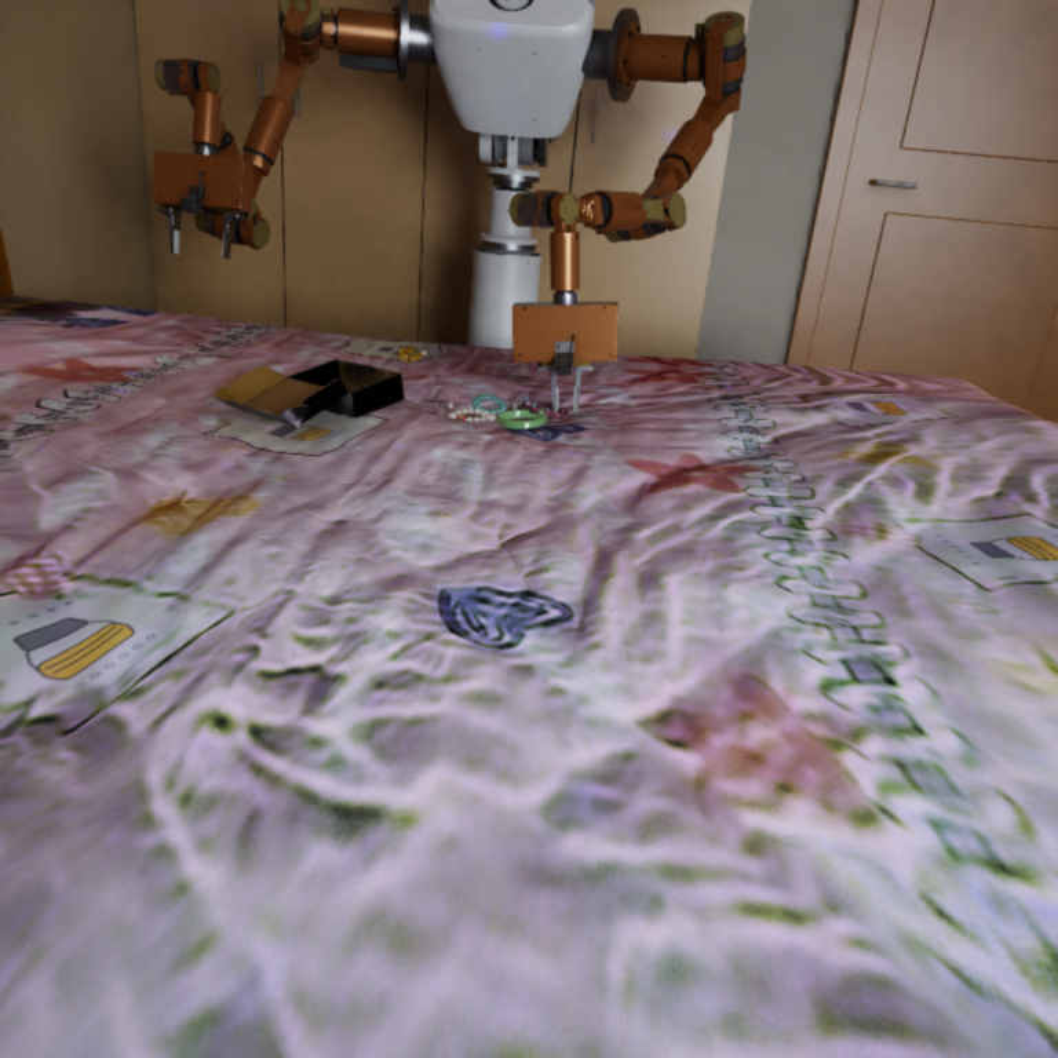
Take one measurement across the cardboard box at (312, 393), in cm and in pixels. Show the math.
Physical size ~ 26.2 cm
Edge pixels: (224, 402), (403, 385)
Size in the image = sqrt((403 - 224)**2 + (402 - 385)**2) = 180 px
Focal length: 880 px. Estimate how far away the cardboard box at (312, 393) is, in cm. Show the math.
Depth = focal length * physical size / size in the image = 880 * 26.2 / 180 = 128.1 cm
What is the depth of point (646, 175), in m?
2.332
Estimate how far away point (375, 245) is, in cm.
249.1
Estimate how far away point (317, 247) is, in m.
2.513
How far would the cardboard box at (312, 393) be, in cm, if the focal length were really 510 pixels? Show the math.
Depth = focal length * physical size / size in the image = 510 * 26.2 / 180 = 74.2 cm
